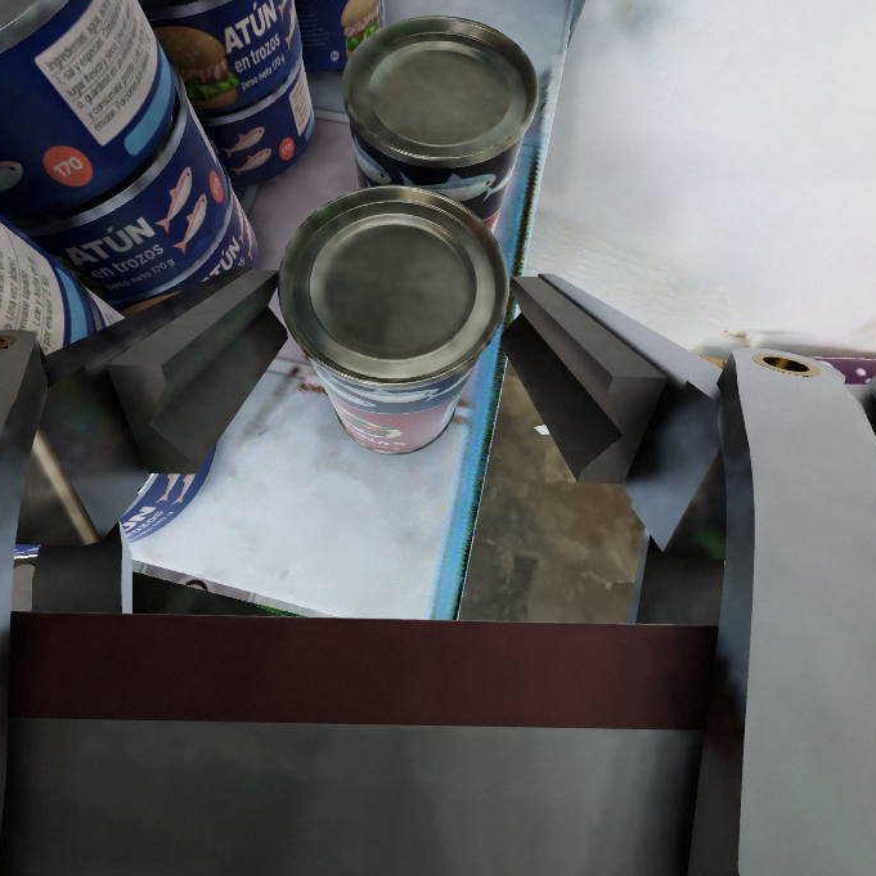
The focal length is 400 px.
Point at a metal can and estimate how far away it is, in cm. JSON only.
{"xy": [378, 313], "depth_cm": 9.5}
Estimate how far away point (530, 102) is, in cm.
11.1
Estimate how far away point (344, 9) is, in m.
0.208
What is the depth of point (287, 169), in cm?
21.1
